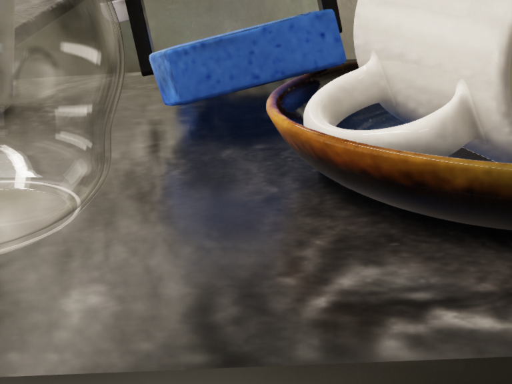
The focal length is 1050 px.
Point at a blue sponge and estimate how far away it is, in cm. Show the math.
Pixel: (255, 45)
Opposite edges: (156, 81), (339, 34)
Size in pixels = sqrt((339 - 156)^2 + (81 - 34)^2) = 189 px
Actual size: about 7.7 cm
Depth = focal length * actual size / size in pixels = 1050 * 7.7 / 189 = 42.8 cm
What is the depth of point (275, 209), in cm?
34.7
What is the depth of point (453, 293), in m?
0.273
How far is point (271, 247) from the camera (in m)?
0.315
